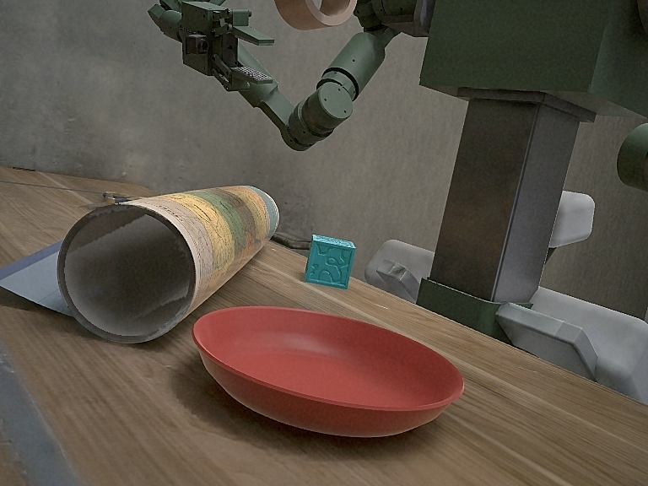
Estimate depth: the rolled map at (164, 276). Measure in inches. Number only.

22.7

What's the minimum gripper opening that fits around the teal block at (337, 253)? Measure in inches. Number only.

2.0

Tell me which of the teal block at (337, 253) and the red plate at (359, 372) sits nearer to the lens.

red plate

